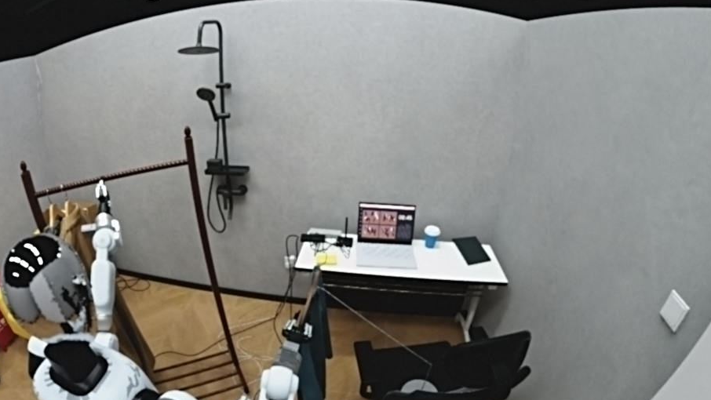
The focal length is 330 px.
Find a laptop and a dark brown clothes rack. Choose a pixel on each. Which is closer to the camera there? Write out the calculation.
Laptop: at (370, 225), depth: about 194.3 cm
Dark brown clothes rack: at (204, 238), depth: about 145.2 cm
Compare the depths: 145.2 < 194.3
Answer: dark brown clothes rack
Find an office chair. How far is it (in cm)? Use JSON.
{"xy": [472, 373], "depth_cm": 83.5}
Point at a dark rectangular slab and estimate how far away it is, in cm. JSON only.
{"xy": [470, 253], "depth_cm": 188.9}
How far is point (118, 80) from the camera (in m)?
1.906
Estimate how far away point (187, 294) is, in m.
2.617
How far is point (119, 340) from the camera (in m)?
1.238
